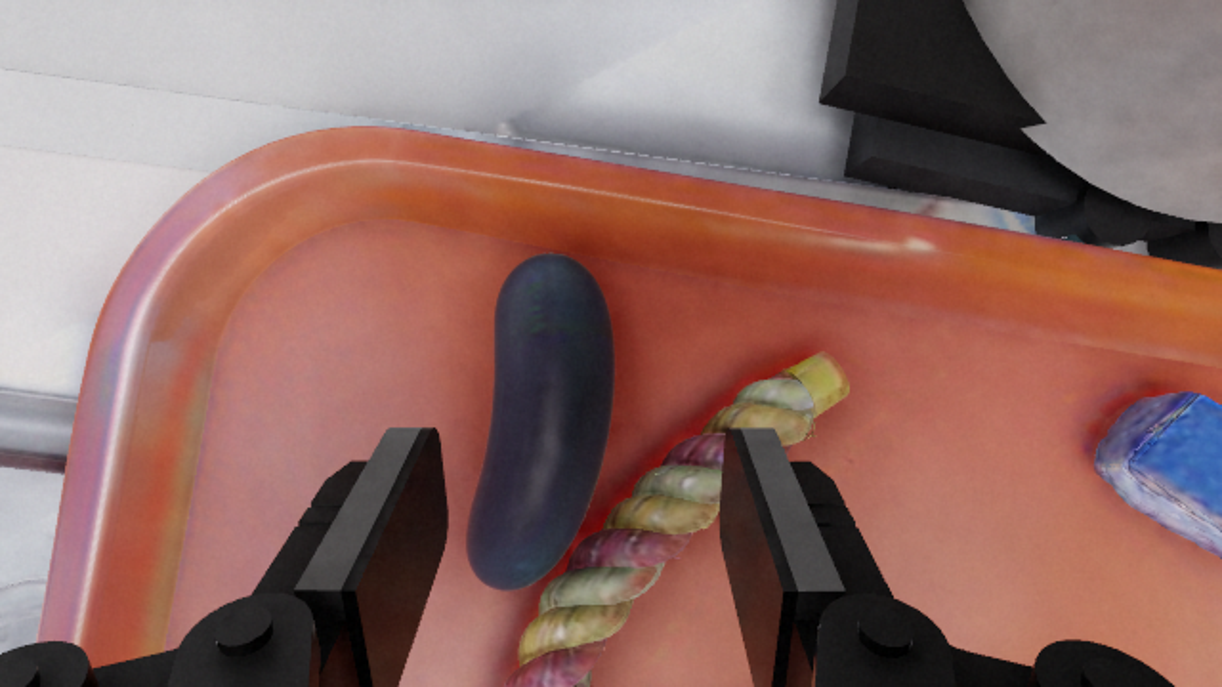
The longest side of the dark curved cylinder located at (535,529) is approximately 2.7 inches.
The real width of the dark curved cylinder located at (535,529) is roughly 1.0 inches.
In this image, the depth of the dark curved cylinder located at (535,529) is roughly 5.7 inches.
